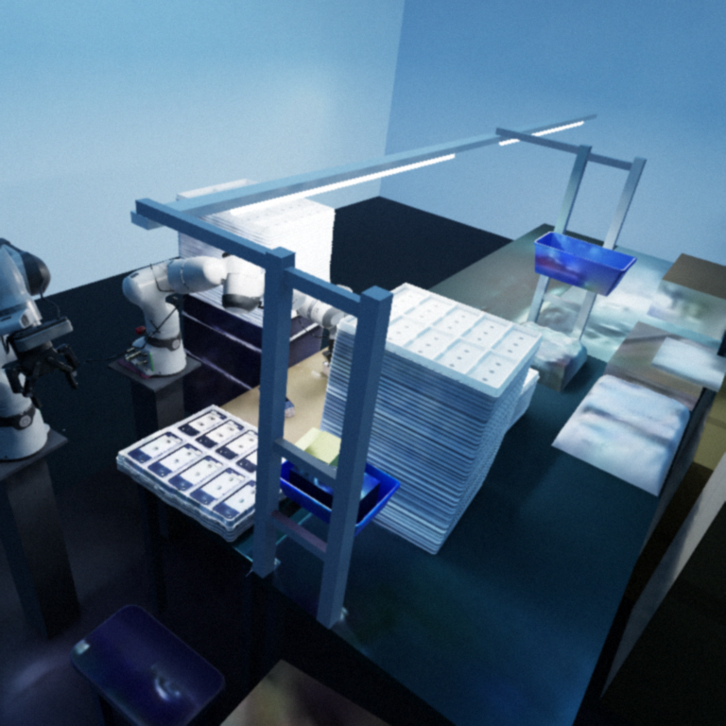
For this image, is the camera closer to pixel [251, 587] or not, when compared with pixel [275, 493]?
1: Yes
2: No
2
Does pixel [311, 357] appear deeper in the image than pixel [22, 355]?
1: No
2: Yes
2
Guess how far pixel [152, 408] is from the lens.
1: 3.6 feet
2: 1.8 feet
3: 7.1 feet
3
the depth at pixel [229, 421]?
1: 0.7 feet
2: 3.2 feet
3: 1.5 feet
4: 6.7 feet
4
What's the z-distance of pixel [159, 269] from the camera?
1: 2.2 feet
2: 1.3 feet
3: 6.3 feet
4: 3.7 feet
3
Kindly provide the distance between pixel [275, 493] and pixel [22, 355].
1: 1.4 feet
2: 2.1 feet
3: 3.2 feet
2
